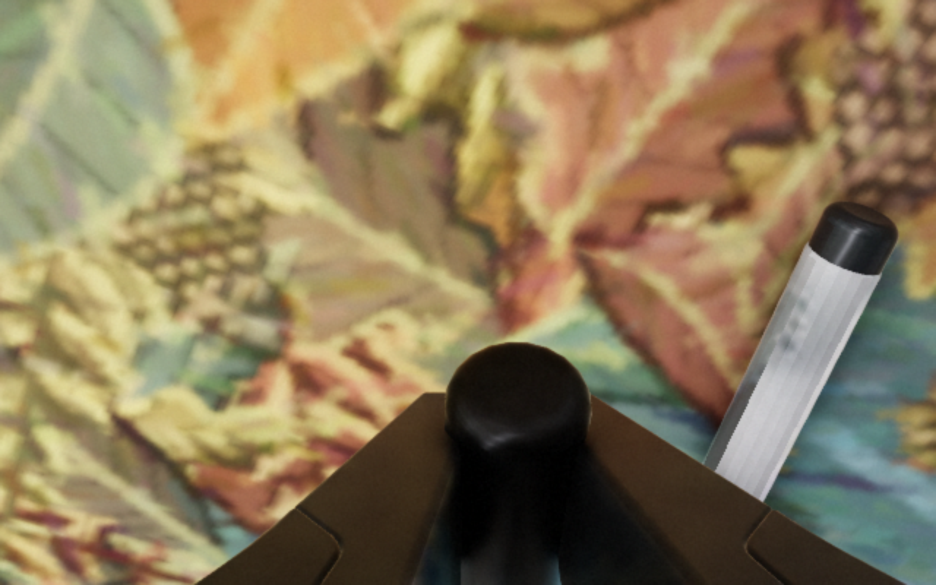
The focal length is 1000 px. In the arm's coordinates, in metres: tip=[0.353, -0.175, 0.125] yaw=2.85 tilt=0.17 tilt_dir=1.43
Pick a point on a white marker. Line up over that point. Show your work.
White marker: pixel (837, 246)
Going straight down, the gripper lands at: (464, 162)
Error right in the image: about 0.066 m
Error up in the image: about -0.011 m
Image right, in the arm's axes = (cos(yaw), sin(yaw)) = (cos(2.85), sin(2.85)) = (-0.958, 0.287)
Image up, in the arm's axes = (-sin(yaw), cos(yaw)) = (-0.287, -0.958)
Move = error right * image right + error up * image up = 0.066 * (-0.958, 0.287) + (-0.011) * (-0.287, -0.958) = (-0.060, 0.029) m
Goal = tip + move = (0.353, -0.175) + (-0.060, 0.029) = (0.293, -0.146) m
Distance to move = sqrt((-0.060)^2 + 0.029^2) = 0.067 m
Lined up already (within 0.02 m)? 0.067 >= 0.02, so no
